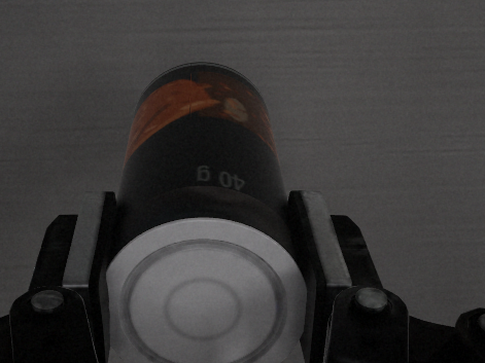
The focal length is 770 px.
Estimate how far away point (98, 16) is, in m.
0.268
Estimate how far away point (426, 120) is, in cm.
28.8
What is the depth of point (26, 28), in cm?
26.9
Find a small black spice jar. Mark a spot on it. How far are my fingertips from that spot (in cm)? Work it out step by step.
Where the fingertips would meet: at (200, 221), depth ≈ 17.2 cm
Small black spice jar: at (197, 142), depth ≈ 16.7 cm
Forward = object depth − fingertip depth = 16.7 − 17.2 = -0.5 cm
Right of the fingertips ≈ -0.1 cm
Down from the fingertips ≈ -1.8 cm
Straight-line distance = √(forward² + right² + down²) = √((-0.5)² + (-0.1)² + (-1.8)²) = 1.9 cm
